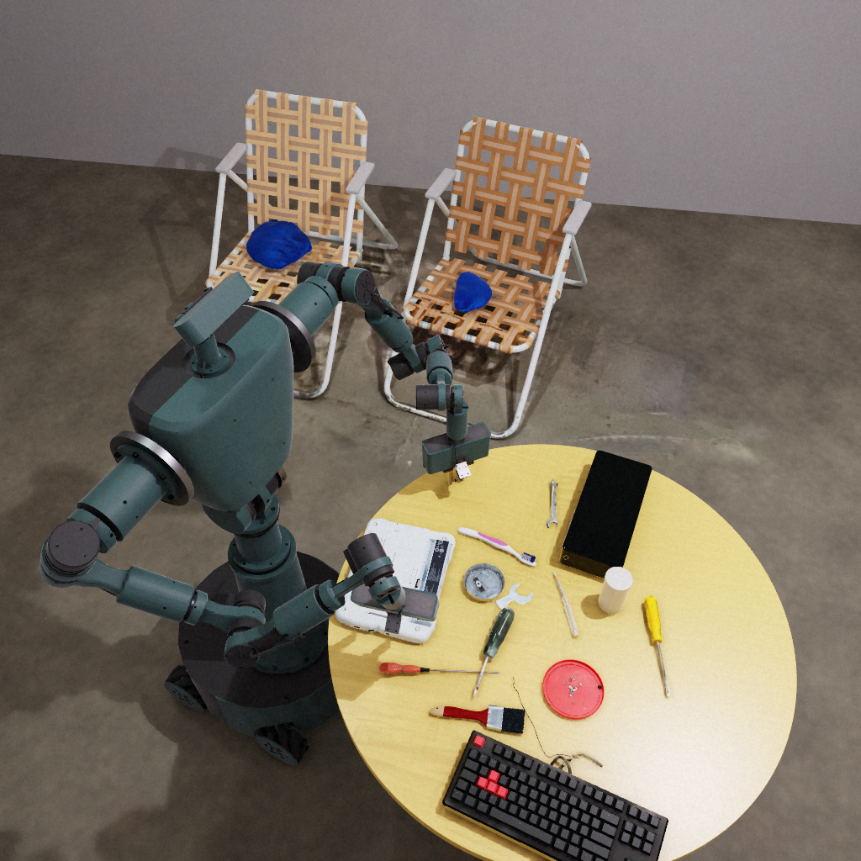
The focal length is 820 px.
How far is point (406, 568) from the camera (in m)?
1.773
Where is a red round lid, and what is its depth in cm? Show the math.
Position in the image: (584, 702)
Edges: (550, 666), (596, 712)
Apparent span = sqrt((596 - 550)**2 + (712 - 666)**2) = 65 px
Real span ~ 12.1 cm
Distance from the camera = focal length * real span / apparent span = 820 * 12.1 / 65 = 152.6 cm
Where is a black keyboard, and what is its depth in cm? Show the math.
Position in the image: (524, 811)
Edges: (538, 854), (574, 775)
Apparent span = sqrt((574 - 538)**2 + (854 - 775)**2) = 87 px
Real span ~ 14.6 cm
Distance from the camera = focal length * real span / apparent span = 820 * 14.6 / 87 = 137.6 cm
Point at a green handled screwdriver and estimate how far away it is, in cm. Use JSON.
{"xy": [502, 618], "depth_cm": 169.2}
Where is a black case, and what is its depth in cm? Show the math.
Position in the image: (608, 474)
Edges: (576, 506), (635, 524)
Apparent span = sqrt((635 - 576)**2 + (524 - 506)**2) = 62 px
Real span ~ 13.2 cm
Distance from the camera = focal length * real span / apparent span = 820 * 13.2 / 62 = 174.6 cm
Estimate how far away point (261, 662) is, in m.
2.164
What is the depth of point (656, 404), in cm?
314.1
